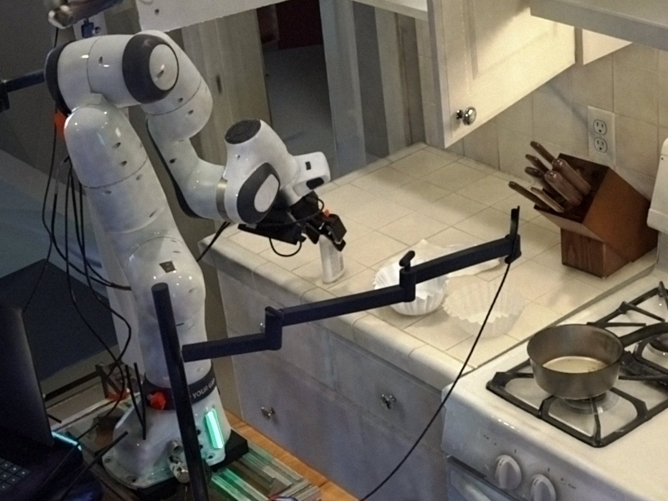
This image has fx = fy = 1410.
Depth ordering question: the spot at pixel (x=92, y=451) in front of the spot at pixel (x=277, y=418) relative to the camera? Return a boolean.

True

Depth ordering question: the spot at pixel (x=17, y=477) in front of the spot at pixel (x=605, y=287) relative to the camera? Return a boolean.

True

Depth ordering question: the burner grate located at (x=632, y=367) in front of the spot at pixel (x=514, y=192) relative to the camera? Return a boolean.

True

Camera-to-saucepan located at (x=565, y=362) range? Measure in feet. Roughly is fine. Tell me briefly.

Around 8ft.

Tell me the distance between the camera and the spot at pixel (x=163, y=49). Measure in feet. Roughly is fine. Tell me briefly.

Estimated at 7ft.

